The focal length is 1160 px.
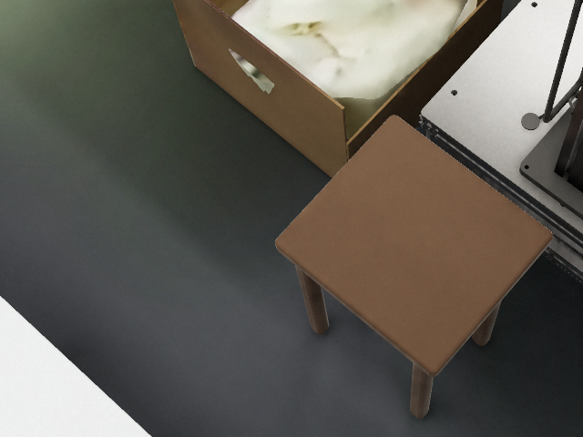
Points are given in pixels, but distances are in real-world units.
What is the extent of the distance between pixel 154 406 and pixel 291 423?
0.246 meters

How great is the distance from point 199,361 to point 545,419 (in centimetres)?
61.5

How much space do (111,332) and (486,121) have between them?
803mm

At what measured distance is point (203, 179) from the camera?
7.252 feet

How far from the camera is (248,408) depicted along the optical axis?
2.051 metres

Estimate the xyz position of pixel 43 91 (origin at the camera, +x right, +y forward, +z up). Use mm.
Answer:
(-492, 2305, 252)

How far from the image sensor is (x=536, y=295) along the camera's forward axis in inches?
81.85

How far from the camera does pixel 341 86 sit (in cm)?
197.3

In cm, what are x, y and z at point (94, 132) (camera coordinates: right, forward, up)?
(-38.4, 226.4, 16.8)

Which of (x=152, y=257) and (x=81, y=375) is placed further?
(x=152, y=257)

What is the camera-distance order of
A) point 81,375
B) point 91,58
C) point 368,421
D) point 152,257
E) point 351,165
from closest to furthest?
point 81,375 < point 351,165 < point 368,421 < point 152,257 < point 91,58

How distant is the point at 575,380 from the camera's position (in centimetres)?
202.1

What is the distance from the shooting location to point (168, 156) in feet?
7.328

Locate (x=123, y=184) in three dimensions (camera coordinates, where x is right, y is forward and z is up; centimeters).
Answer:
(-32.1, 222.1, 6.5)

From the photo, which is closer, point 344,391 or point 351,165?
point 351,165

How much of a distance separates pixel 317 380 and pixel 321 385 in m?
0.012

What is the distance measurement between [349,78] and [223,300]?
1.549ft

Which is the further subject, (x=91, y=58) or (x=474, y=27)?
(x=91, y=58)

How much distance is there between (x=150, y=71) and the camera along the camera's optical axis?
2301 mm

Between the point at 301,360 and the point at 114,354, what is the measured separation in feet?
1.118

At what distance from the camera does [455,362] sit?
2049mm

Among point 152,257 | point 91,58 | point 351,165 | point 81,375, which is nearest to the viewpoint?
point 81,375

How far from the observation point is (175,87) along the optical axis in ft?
7.493
